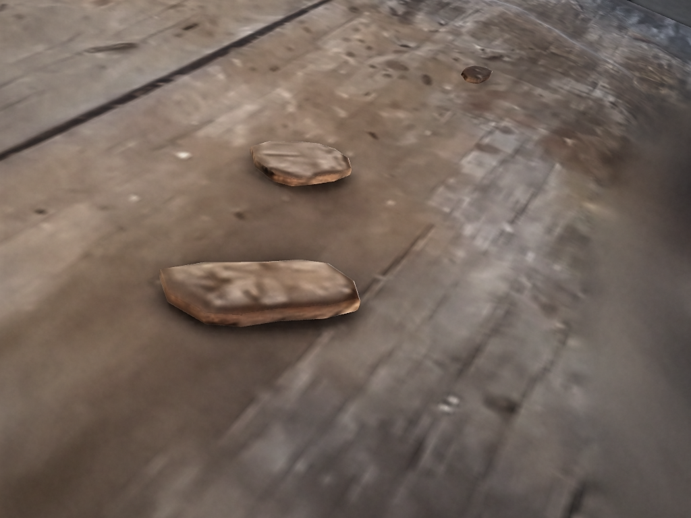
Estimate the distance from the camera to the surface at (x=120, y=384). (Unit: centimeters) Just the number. 12.2
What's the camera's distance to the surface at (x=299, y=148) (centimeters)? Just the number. 18.5
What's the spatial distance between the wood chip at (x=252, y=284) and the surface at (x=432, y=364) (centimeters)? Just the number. 4.6
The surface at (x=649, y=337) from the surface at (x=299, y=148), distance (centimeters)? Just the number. 11.2
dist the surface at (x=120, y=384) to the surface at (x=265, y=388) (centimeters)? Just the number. 2.9
